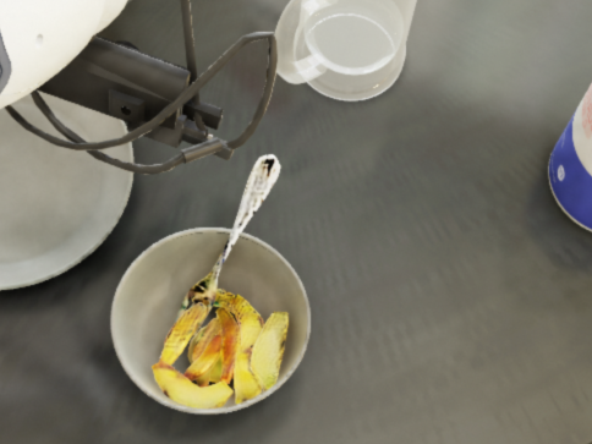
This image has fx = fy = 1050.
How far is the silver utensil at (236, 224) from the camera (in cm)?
77.4
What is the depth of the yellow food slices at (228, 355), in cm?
75.6
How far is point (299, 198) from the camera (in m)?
0.83
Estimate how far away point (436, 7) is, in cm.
89.9
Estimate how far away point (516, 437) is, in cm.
77.5
